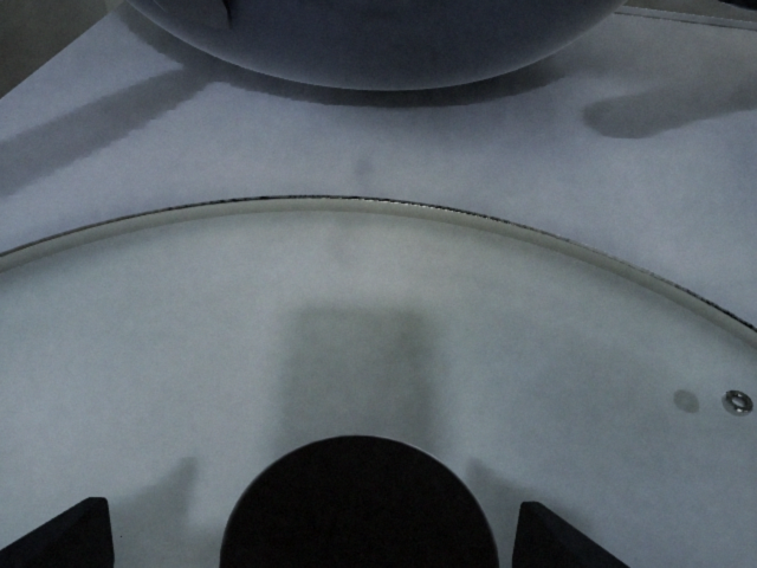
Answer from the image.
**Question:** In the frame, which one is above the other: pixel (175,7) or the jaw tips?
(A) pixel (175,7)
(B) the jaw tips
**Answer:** A

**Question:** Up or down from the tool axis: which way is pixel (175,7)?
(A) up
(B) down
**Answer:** A

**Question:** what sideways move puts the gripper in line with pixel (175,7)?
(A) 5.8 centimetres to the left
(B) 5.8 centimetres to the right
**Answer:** A

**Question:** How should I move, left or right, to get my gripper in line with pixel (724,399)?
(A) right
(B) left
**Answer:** A

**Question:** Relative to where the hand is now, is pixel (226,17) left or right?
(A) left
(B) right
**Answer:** A

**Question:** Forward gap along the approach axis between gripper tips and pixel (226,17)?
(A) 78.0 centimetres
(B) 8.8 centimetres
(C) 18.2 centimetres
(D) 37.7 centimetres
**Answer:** C

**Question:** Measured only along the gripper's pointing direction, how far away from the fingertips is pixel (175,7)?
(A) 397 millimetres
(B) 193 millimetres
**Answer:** B

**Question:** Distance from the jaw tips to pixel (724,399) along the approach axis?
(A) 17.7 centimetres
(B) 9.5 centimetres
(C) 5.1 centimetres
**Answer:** C

